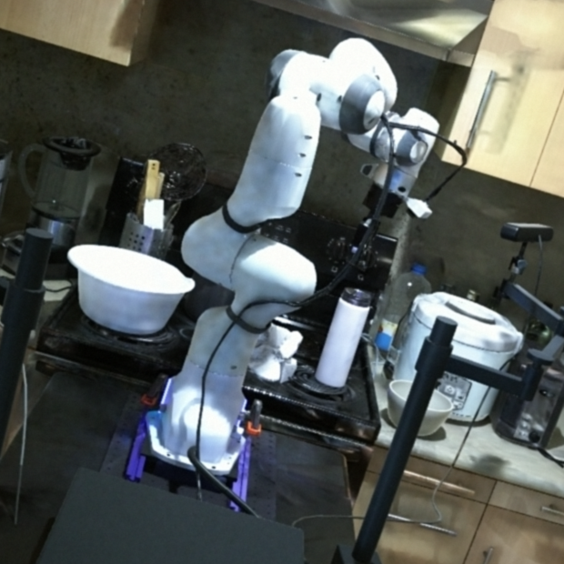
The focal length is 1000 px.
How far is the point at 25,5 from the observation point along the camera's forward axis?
2307 millimetres

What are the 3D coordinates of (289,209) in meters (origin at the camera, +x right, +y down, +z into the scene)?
(0.013, -0.122, 1.685)

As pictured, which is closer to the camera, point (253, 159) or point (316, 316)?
point (253, 159)

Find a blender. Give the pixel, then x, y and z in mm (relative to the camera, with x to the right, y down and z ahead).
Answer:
[52, 191], at (-576, -227, 2511)

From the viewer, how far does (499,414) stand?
8.043 feet

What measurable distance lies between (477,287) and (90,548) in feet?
5.542

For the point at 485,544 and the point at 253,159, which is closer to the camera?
the point at 253,159

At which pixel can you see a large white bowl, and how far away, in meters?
[119,303], 2.137 meters

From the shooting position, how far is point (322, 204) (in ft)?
8.899

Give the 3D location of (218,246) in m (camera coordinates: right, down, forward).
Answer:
(-0.108, -0.060, 1.711)

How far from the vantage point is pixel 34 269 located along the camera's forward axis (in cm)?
115.8

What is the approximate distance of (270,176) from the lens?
1.653 metres

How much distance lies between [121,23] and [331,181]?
2.337 ft

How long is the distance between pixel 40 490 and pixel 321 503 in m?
0.521

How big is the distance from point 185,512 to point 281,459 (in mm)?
492

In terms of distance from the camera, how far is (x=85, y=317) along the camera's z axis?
7.419 feet

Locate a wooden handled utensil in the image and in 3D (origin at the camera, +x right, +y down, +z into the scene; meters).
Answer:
(148,191), at (-0.318, -0.216, 2.391)

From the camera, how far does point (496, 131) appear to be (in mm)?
2362

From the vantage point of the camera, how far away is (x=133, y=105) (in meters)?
2.649

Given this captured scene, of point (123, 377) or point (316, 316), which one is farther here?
point (316, 316)
